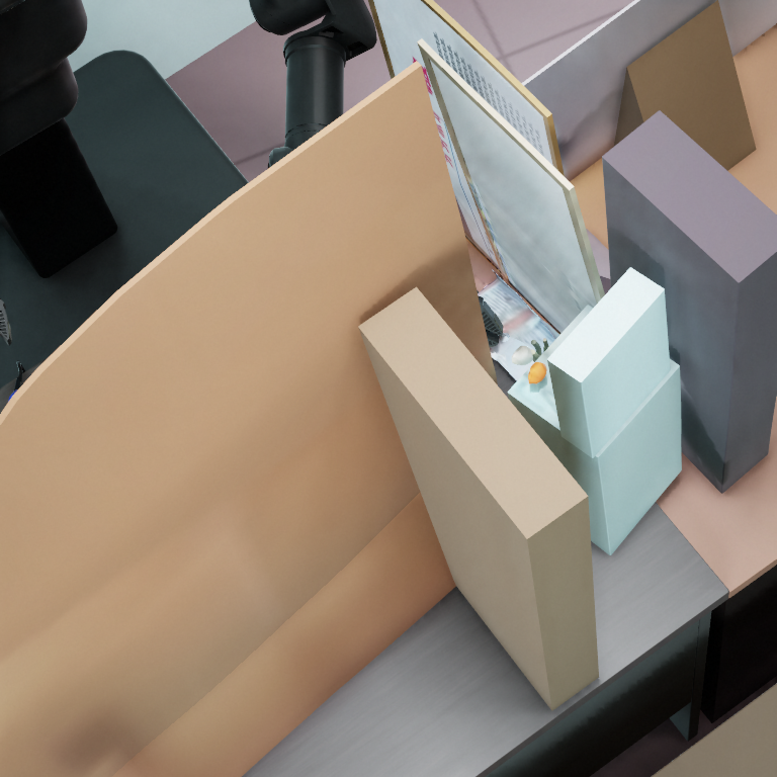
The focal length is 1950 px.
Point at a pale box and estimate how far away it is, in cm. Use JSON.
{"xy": [595, 409], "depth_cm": 208.2}
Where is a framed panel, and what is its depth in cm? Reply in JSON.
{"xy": [557, 248], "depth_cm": 220.8}
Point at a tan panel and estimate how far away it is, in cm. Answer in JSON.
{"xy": [310, 366], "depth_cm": 189.8}
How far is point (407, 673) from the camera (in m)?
2.370
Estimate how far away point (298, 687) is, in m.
2.320
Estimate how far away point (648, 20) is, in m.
2.365
